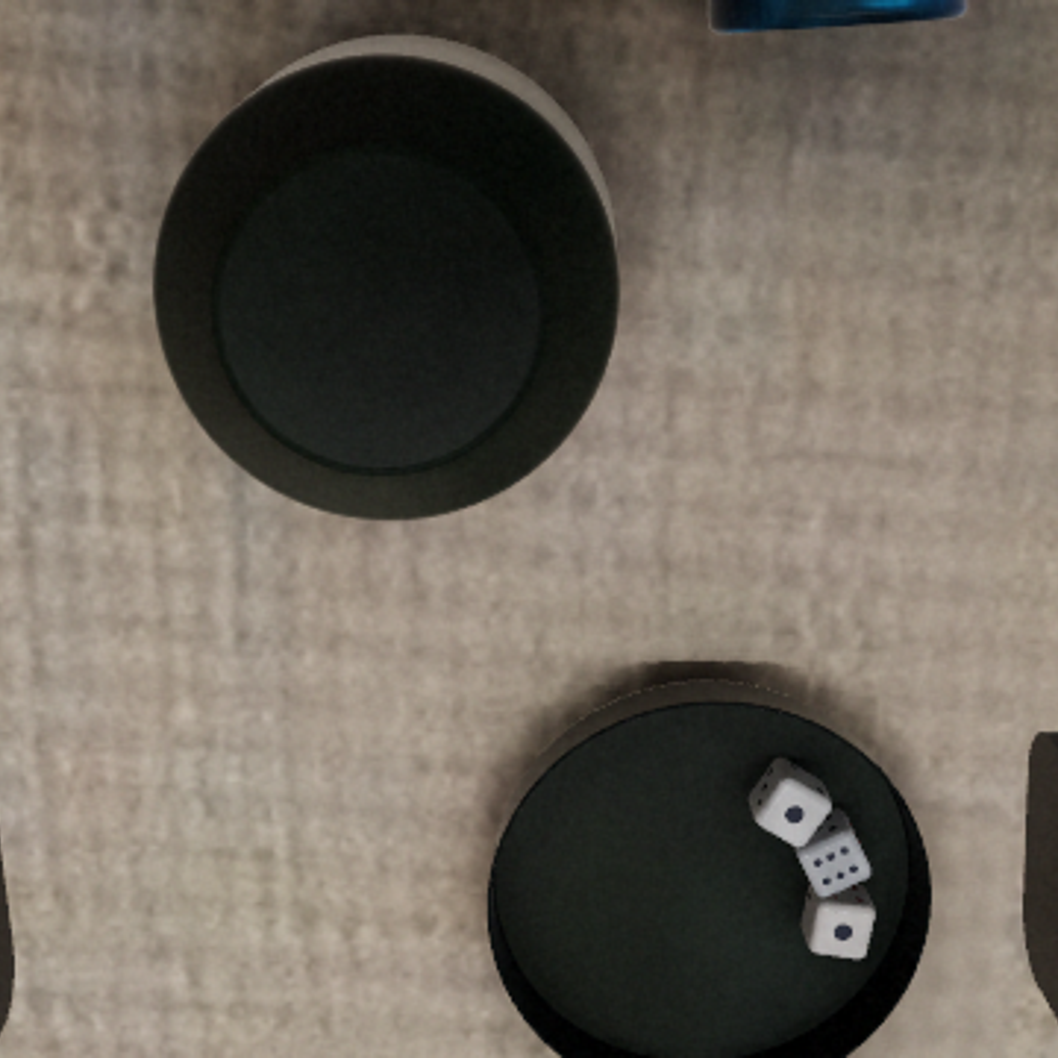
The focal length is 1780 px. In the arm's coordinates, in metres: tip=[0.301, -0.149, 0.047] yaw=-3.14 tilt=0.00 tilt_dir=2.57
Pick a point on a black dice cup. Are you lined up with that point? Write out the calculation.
Black dice cup: pixel (424, 357)
Going straight down, the gripper lands at: (504, 481)
Gap right in the image ≈ -0.011 m
Gap up in the image ≈ 0.023 m
Image right, in the arm's axes = (cos(yaw), sin(yaw)) = (cos(-3.14), sin(-3.14)) = (-1.000, -0.002)
Image up, in the arm's axes = (-sin(yaw), cos(yaw)) = (0.002, -1.000)
Move = gap right * image right + gap up * image up = -0.011 * (-1.000, -0.002) + 0.023 * (0.002, -1.000) = (0.011, -0.023) m
Target = tip + move = (0.301, -0.149) + (0.011, -0.023) = (0.312, -0.172) m
Distance to move = sqrt(0.011^2 + (-0.023)^2) = 0.025 m
Lined up (within 0.02 m)? 0.025 >= 0.02, so no
